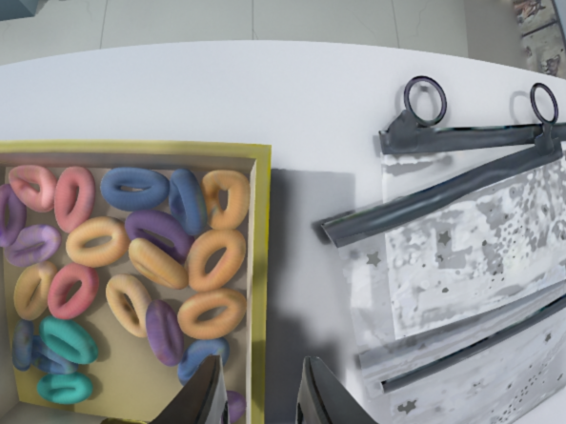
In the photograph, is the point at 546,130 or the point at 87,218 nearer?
the point at 87,218

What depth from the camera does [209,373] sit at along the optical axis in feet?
0.259

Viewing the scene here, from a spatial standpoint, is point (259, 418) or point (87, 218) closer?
point (259, 418)

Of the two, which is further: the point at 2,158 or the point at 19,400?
the point at 19,400

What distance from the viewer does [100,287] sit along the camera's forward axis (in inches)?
5.41

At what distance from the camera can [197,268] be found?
135 millimetres

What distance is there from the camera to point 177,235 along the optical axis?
0.441 feet

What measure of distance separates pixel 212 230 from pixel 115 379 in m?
0.077

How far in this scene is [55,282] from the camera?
5.01 inches

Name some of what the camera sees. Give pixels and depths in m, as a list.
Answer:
- clear star zip pouch [448,395]: 0.135 m
- peach ring [233,257]: 0.137 m
- pink ring [71,212]: 0.129 m

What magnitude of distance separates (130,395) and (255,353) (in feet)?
0.242

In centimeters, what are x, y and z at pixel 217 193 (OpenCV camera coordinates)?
(-2.4, -0.7, 13.9)

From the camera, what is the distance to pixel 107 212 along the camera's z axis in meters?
0.138

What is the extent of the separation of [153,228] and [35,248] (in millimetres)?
52

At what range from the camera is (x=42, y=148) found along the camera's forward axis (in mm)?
99

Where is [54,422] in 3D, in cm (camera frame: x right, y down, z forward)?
(-9.7, 8.8, 12.1)

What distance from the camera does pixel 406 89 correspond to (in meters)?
0.154

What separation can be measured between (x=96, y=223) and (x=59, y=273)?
26mm
